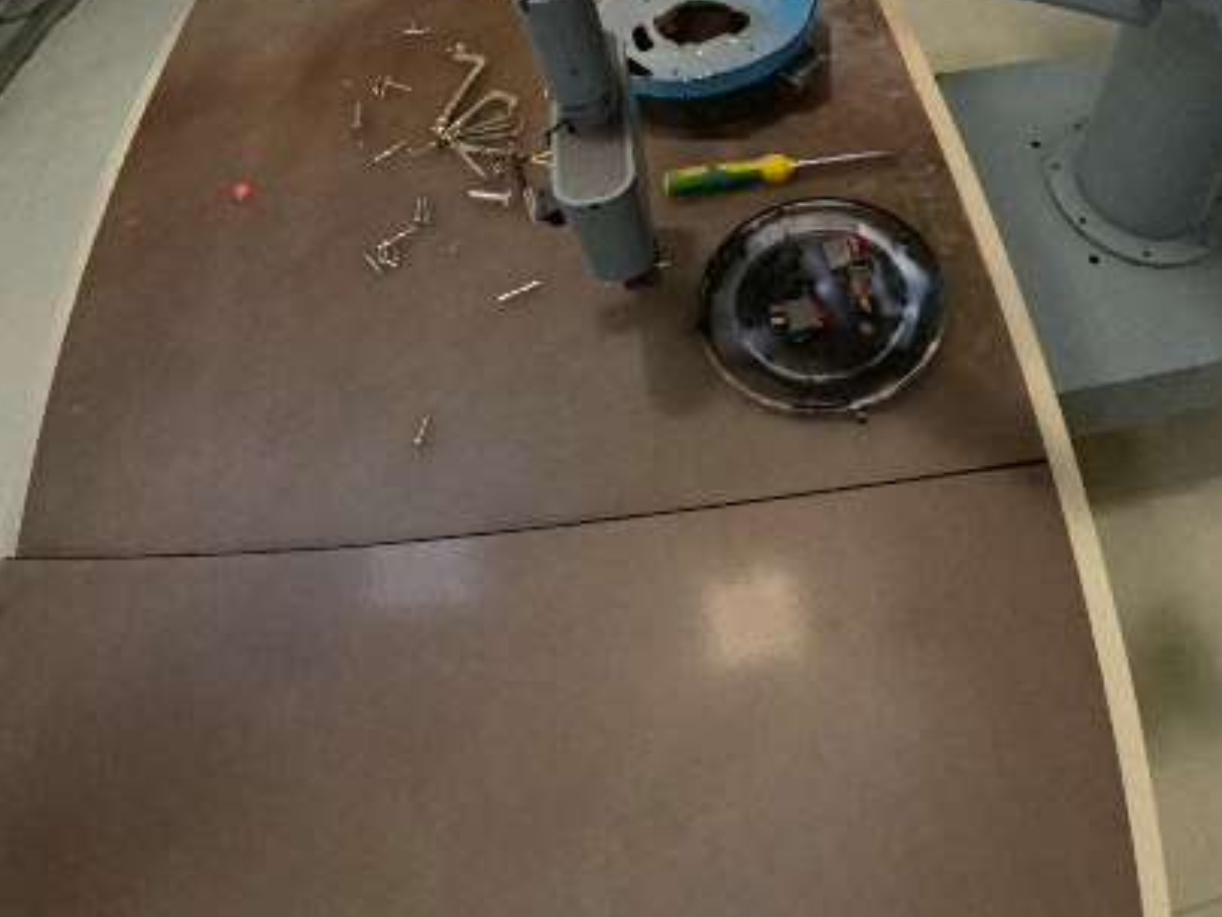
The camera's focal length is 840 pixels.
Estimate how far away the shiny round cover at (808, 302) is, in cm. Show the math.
Real size ~ 19.6 cm
Edge pixels: (700, 281), (942, 330)
Size in pixels = sqrt((942 - 700)**2 + (330 - 281)**2) = 247 px
Distance = focal length * real size / size in pixels = 840 * 19.6 / 247 = 66.7 cm
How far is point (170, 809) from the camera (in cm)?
52.6
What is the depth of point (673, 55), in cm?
74.6
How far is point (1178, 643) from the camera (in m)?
0.985
